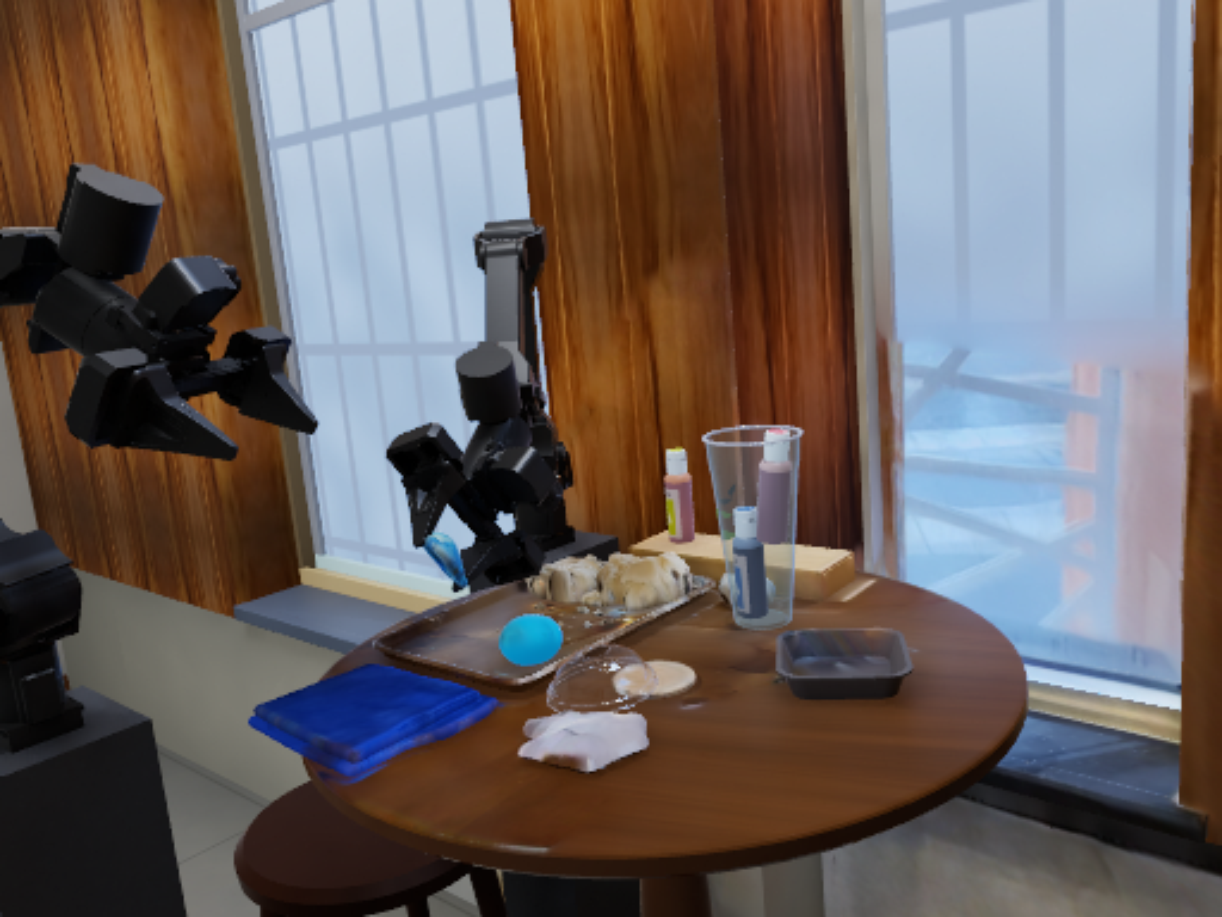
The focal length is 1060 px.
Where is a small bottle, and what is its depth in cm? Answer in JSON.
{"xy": [683, 517], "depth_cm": 118.1}
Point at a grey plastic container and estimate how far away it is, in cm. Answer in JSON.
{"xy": [826, 672], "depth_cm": 87.7}
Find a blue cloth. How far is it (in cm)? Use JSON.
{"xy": [335, 717], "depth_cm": 83.9}
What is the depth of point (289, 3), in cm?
201.2
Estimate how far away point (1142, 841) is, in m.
1.231
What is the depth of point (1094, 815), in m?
1.262
